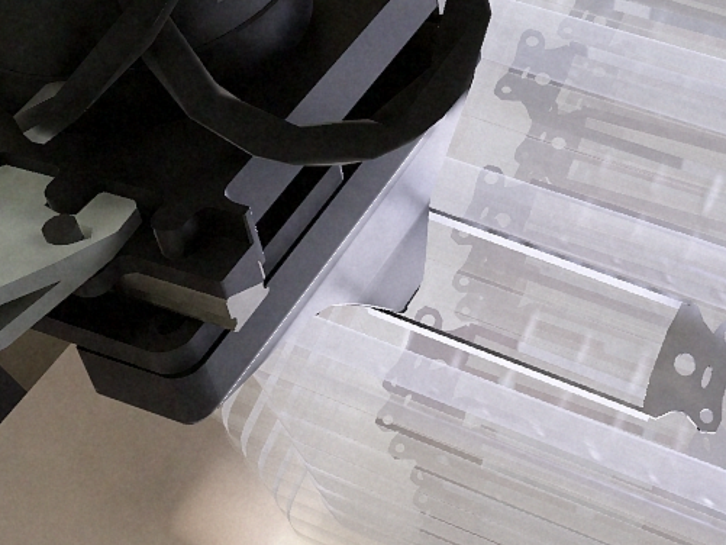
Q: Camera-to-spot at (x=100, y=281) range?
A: approximately 6.7 inches
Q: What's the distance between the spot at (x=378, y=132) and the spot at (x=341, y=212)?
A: approximately 1.8 inches
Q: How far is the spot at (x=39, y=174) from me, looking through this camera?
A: approximately 7.2 inches
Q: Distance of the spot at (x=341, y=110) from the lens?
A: approximately 7.6 inches
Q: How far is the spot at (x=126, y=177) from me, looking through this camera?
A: approximately 6.9 inches
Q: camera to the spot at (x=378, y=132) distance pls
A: approximately 6.3 inches
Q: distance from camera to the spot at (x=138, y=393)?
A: approximately 7.3 inches
